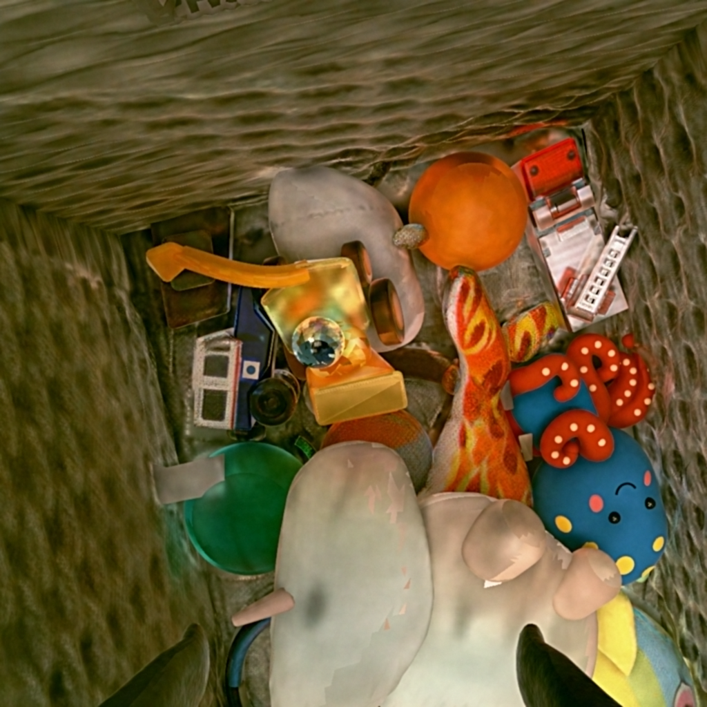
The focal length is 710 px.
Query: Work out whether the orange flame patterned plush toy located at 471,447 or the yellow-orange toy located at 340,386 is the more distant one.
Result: The orange flame patterned plush toy.
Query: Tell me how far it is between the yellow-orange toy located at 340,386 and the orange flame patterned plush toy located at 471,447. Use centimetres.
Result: 11.5 centimetres.
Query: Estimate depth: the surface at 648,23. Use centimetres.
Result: 32.6 centimetres.
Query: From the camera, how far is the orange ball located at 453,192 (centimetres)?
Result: 43.4 centimetres.
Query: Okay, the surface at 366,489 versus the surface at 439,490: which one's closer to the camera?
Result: The surface at 366,489.
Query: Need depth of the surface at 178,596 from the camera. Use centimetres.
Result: 46.3 centimetres.
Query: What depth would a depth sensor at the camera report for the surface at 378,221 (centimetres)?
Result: 43.9 centimetres.
